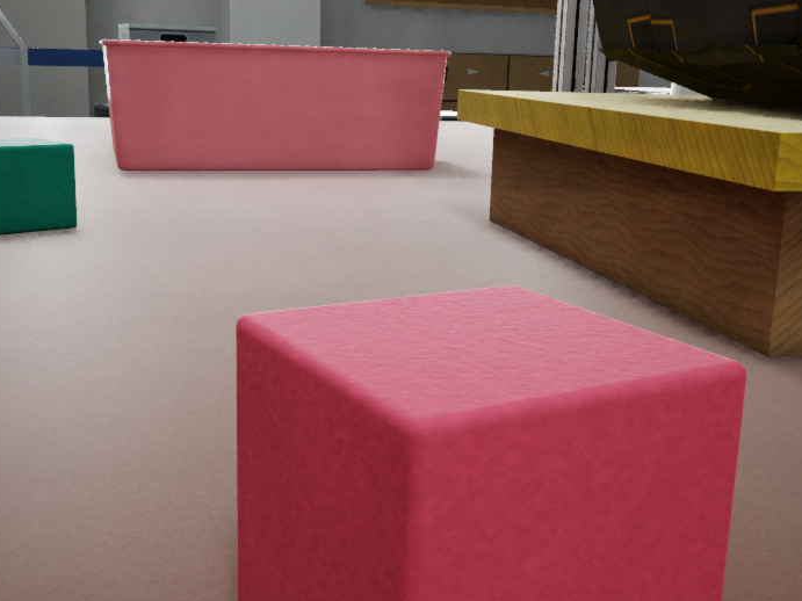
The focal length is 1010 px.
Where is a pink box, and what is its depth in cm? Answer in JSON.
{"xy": [266, 91], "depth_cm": 90.3}
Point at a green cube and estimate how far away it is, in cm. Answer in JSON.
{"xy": [8, 195], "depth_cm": 57.3}
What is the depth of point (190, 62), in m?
0.877
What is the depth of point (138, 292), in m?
0.454
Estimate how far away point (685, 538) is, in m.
0.158
